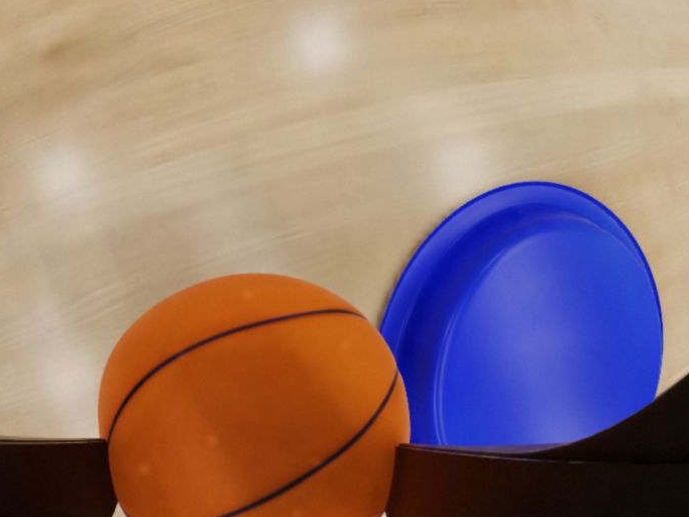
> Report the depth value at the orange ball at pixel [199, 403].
7.3 cm
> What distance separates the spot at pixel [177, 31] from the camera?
21.1 cm
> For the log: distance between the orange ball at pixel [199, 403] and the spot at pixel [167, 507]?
2.3 cm
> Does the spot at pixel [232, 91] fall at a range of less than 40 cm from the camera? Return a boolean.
True
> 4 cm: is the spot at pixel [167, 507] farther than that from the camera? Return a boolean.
True
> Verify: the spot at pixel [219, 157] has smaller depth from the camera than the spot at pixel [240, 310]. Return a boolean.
False
